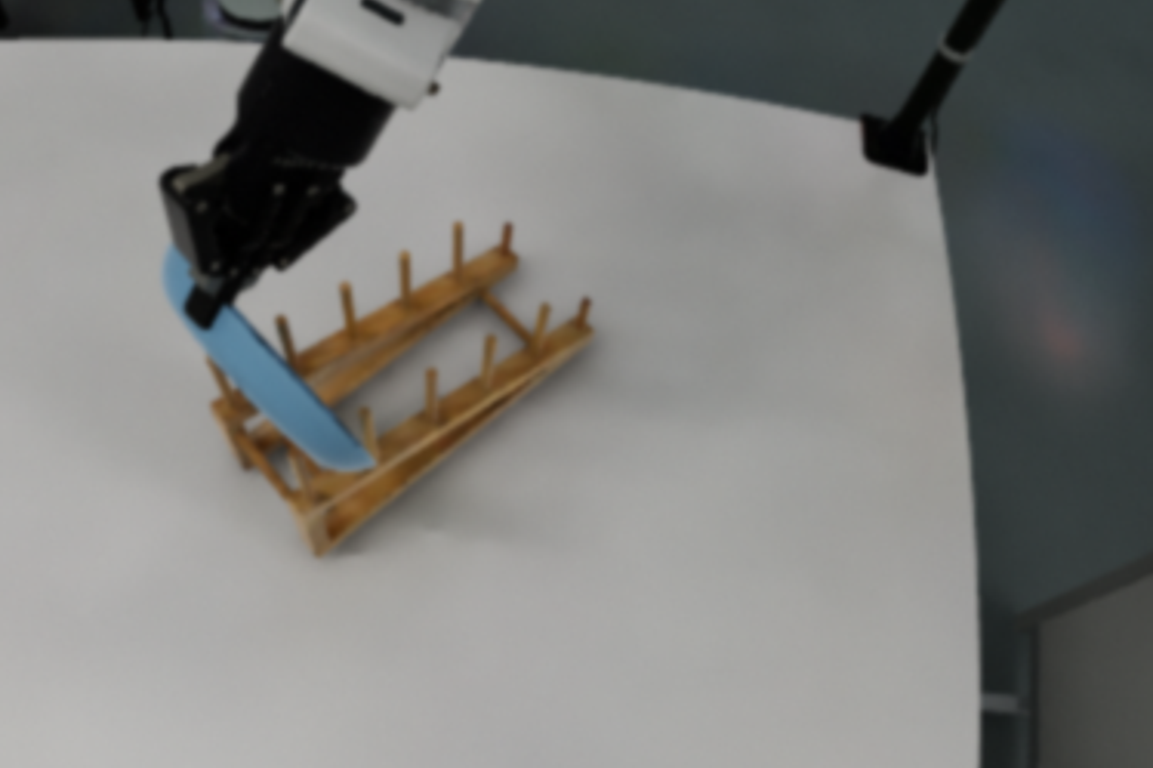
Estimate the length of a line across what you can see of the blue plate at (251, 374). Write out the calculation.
Actual size ≈ 17.2 cm
Edges: (160, 269), (356, 471)
Size in pixels = √((356 - 160)² + (471 - 269)²) = 281 px
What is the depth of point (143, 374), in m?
0.828
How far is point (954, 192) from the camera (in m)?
1.918
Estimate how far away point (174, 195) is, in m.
0.443
